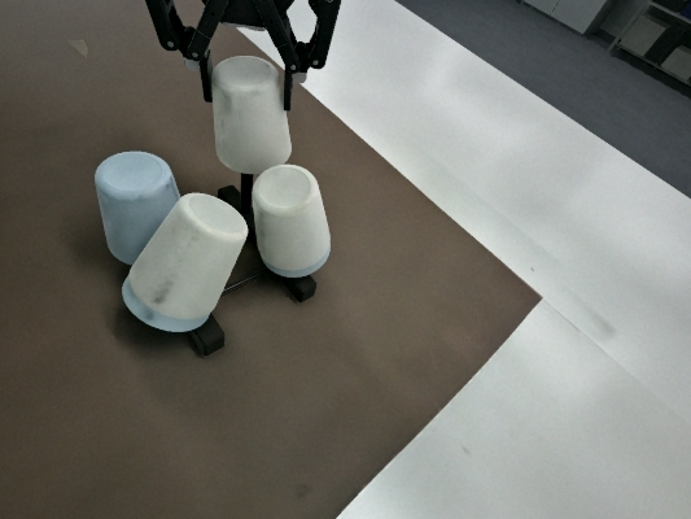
Q: Which is farther away in this picture, pixel (x=445, y=363) or pixel (x=550, y=145)?
A: Pixel (x=550, y=145) is further.
Q: what is distance of the white cup at (x=259, y=103) to the camera
A: Looks like 32.5 cm.
Q: i need the depth for pixel (x=632, y=196)
A: Somewhere near 78.0 cm.
Q: From where this photo was taken, how far away is pixel (x=29, y=363)?
A: Roughly 31.2 cm from the viewpoint.
